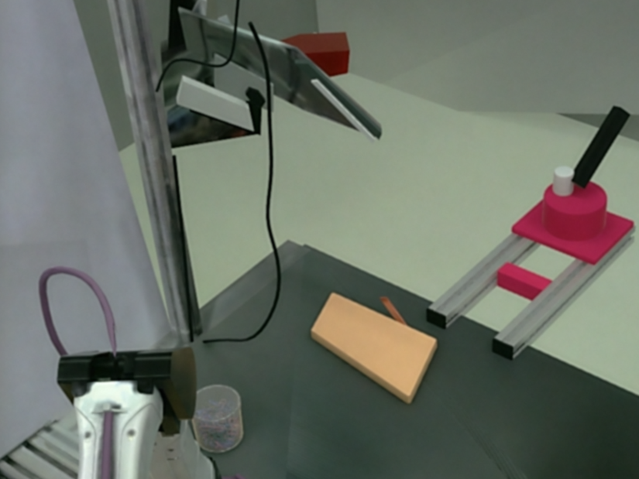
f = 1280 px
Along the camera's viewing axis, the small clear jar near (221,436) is one hundred fifty-one centimetres out.
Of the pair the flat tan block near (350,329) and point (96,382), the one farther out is the flat tan block near (350,329).
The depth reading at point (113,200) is one hundred fifty-five centimetres.
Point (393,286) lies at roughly one hundred seventy-five centimetres from the camera.
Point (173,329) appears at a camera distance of one hundred sixty-nine centimetres.
